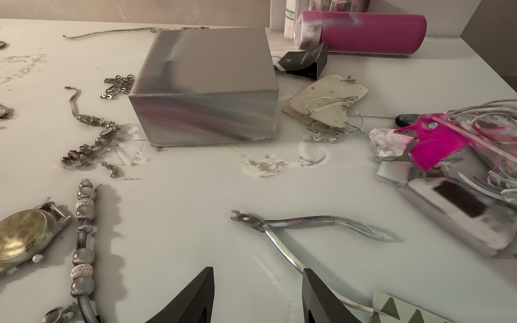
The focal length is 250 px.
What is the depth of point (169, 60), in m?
0.23
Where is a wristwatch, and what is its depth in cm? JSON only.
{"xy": [19, 231], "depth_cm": 16.5}
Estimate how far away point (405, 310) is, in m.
0.14
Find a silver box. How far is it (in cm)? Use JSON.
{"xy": [190, 86], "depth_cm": 19.7}
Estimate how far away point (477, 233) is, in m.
0.17
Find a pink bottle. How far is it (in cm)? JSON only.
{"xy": [382, 28], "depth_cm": 31.1}
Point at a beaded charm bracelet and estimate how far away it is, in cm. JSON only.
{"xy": [81, 271], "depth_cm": 15.0}
